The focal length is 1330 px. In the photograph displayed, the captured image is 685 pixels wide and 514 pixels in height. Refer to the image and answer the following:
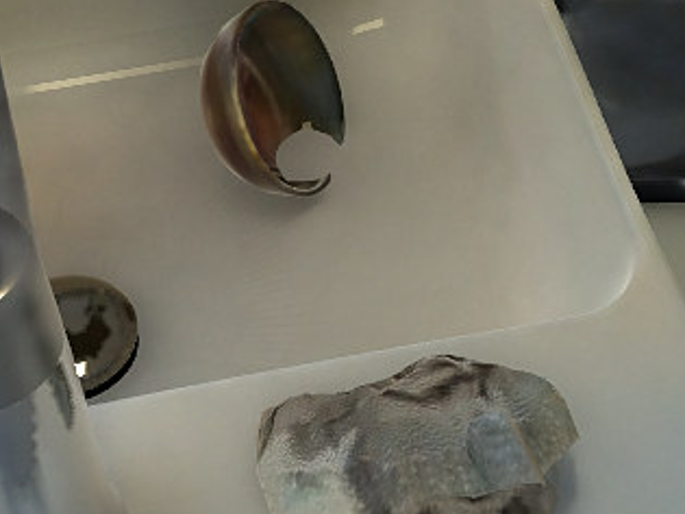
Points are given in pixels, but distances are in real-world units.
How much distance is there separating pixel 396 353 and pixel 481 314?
126 mm

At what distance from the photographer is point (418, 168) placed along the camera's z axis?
2.157 feet

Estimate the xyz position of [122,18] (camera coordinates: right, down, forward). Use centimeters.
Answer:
(-11.6, -12.6, 69.5)

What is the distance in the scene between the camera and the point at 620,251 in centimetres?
53.0

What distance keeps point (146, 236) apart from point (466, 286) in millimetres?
155

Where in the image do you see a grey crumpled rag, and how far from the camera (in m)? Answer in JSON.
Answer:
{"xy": [455, 467], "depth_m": 0.406}

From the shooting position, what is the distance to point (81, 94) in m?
0.695

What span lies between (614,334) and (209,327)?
19.6 centimetres

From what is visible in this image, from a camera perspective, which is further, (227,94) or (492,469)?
(227,94)

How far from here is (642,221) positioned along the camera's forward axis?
0.519 meters

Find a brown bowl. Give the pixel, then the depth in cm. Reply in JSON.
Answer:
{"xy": [270, 92], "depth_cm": 67.6}

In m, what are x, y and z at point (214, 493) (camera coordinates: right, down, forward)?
(-0.043, 0.079, 0.442)

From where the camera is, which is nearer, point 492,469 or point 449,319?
point 492,469

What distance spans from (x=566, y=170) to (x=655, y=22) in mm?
223

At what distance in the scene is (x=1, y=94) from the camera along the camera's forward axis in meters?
0.383

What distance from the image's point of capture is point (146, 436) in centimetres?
45.7

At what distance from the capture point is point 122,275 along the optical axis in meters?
0.626

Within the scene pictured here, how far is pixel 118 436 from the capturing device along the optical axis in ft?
1.499
